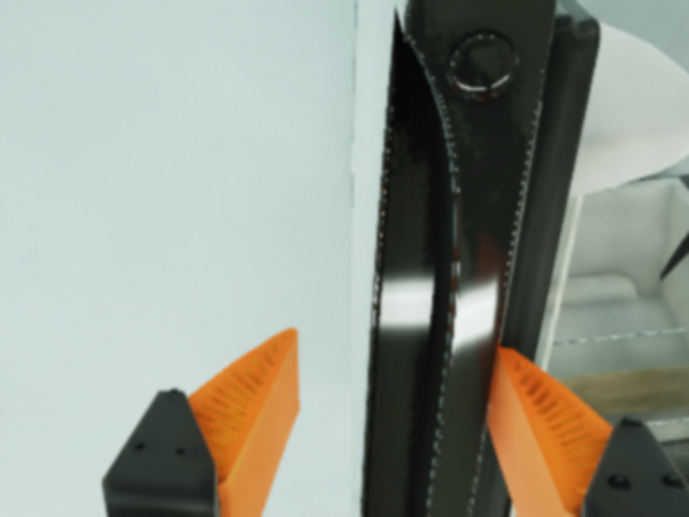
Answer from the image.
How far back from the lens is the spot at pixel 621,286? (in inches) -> 43 inches
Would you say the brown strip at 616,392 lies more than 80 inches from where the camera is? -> no
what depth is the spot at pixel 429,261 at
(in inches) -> 8 inches
